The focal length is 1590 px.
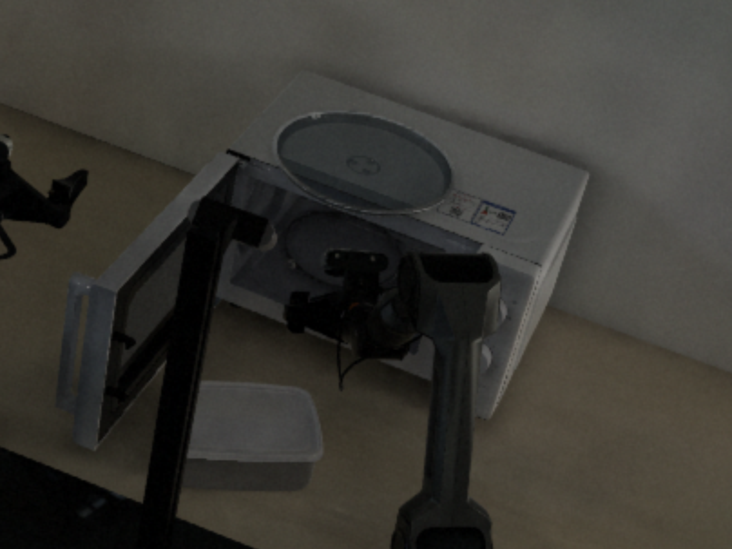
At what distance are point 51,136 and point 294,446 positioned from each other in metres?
0.812

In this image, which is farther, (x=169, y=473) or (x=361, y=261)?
(x=361, y=261)

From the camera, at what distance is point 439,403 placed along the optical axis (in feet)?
5.381

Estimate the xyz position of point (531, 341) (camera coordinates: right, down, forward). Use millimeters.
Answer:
(238, 96, 2288)

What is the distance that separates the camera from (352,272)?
2.002m

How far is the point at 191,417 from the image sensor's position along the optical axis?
163.3cm

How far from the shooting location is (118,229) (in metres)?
2.311

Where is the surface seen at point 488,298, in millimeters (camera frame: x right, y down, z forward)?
(126, 24, 1650)

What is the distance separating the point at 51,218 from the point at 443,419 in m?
0.473

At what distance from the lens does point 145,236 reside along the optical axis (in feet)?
6.101

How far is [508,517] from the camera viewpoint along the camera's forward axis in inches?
77.89

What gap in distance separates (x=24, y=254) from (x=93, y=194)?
0.191m

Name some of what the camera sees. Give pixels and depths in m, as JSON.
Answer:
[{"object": "plastic container", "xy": [236, 481], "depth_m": 1.903}, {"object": "clear glass turntable plate", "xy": [388, 178], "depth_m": 2.067}]

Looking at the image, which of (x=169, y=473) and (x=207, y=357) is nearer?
(x=169, y=473)

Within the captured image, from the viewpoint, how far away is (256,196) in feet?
7.168

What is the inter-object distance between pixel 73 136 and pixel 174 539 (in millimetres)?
892

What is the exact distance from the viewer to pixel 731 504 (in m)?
2.083

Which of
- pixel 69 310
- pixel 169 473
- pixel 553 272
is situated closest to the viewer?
pixel 169 473
